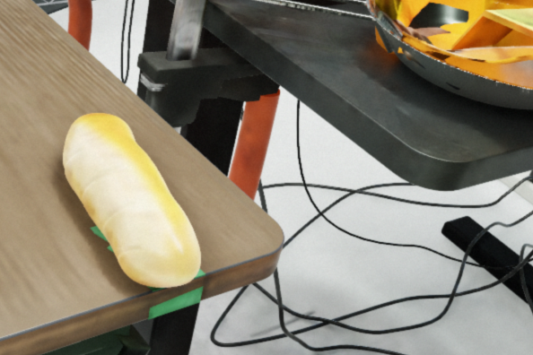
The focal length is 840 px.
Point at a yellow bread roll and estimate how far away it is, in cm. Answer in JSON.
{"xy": [130, 222], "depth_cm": 29.8}
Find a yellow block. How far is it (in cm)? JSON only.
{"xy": [527, 23], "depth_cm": 41.4}
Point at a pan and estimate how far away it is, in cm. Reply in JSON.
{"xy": [476, 76], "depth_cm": 38.8}
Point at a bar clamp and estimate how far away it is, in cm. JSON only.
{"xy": [191, 70], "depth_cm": 47.6}
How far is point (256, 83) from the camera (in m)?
0.514
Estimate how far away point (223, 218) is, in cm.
34.6
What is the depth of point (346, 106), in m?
0.394
